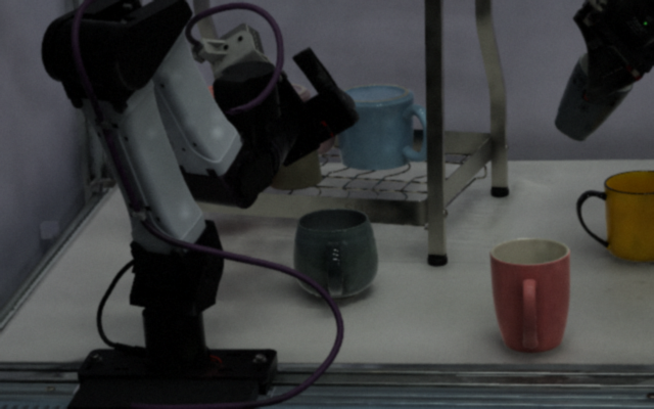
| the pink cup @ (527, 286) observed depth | 2.07 metres. |
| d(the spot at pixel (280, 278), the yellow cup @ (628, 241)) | 0.41 metres. |
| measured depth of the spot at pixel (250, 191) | 2.13 metres. |
